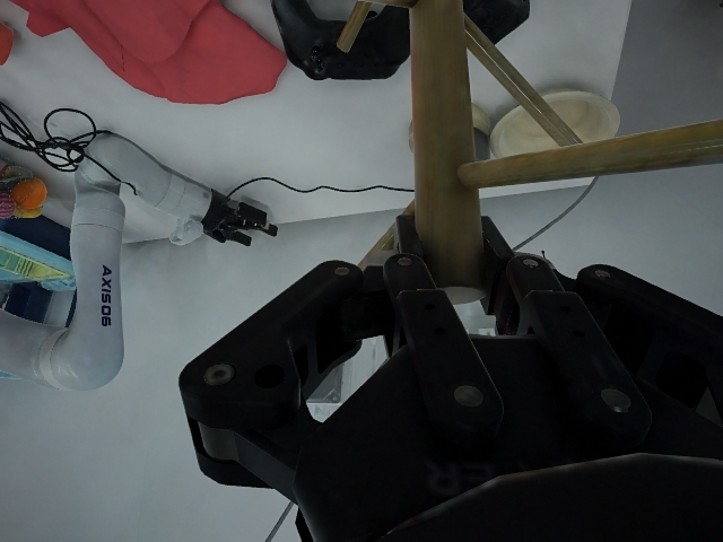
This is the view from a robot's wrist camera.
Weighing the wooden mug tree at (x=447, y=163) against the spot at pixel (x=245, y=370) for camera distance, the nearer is the spot at pixel (x=245, y=370).
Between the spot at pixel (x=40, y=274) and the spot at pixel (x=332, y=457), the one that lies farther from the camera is the spot at pixel (x=40, y=274).
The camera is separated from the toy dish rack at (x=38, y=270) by 1.072 metres.
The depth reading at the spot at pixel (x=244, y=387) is 0.082 metres.
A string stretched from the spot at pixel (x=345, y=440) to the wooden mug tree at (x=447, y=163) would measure 0.105 metres.
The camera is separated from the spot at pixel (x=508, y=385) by 0.087 metres.
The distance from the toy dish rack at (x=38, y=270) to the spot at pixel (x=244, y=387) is 1.254 metres.
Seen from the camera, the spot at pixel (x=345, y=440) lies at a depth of 0.075 metres.
